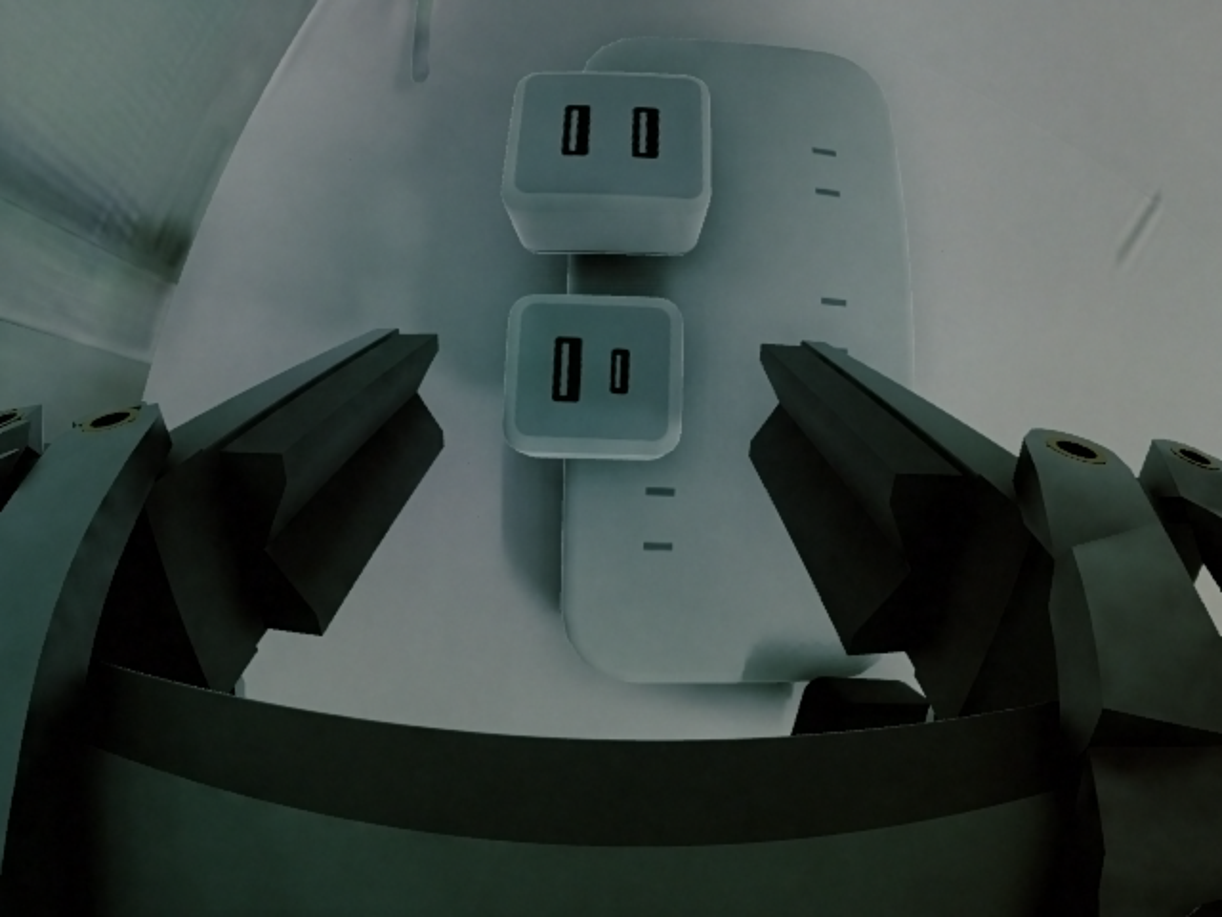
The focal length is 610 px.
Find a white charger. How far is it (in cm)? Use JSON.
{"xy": [571, 404], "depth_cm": 11.5}
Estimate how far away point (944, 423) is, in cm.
6.3
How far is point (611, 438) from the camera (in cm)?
11.5
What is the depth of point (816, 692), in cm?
13.2
